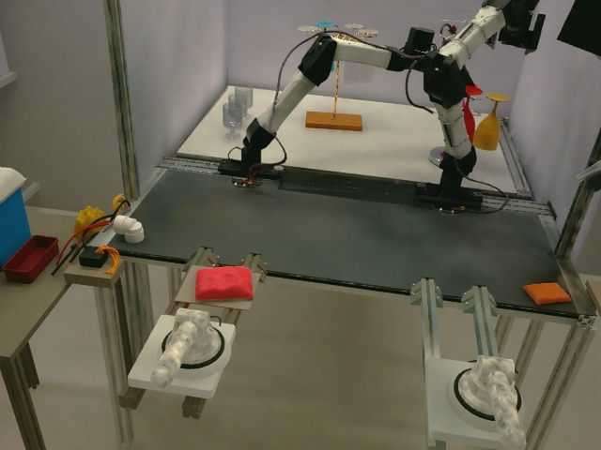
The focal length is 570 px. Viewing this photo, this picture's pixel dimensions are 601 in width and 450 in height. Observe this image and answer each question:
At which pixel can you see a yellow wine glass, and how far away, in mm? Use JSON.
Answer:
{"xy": [490, 142], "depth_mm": 1832}

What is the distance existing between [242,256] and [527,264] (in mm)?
719

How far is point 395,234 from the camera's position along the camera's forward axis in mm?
1524

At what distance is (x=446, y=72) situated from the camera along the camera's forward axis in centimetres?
140.8

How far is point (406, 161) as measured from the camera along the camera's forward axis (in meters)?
1.921

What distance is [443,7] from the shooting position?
7.144ft

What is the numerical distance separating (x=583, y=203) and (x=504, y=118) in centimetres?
106.4

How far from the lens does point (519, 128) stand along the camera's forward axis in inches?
86.05

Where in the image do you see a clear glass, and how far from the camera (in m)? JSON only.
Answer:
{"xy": [228, 110], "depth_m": 1.929}

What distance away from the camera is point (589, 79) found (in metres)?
1.553

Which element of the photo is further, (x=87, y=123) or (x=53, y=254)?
(x=87, y=123)

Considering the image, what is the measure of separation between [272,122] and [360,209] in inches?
14.44

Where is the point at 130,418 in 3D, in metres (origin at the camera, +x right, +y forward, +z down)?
(-0.525, 1.751, 0.598)

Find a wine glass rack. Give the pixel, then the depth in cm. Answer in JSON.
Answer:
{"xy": [332, 117], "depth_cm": 216.0}

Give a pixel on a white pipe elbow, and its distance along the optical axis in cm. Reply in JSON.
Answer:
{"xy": [130, 232], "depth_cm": 140.5}

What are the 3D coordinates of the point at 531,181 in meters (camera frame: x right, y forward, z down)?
(0.796, 1.962, -0.151)

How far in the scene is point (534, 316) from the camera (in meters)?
1.320

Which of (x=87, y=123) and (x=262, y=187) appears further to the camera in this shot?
(x=87, y=123)

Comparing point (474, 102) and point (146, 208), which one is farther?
point (474, 102)

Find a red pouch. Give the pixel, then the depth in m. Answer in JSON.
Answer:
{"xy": [208, 286], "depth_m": 1.215}

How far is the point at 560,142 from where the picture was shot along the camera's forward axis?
5.646 feet

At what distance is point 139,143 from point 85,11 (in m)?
1.099

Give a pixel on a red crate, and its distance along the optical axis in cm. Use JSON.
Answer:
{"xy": [23, 267], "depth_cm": 138.5}
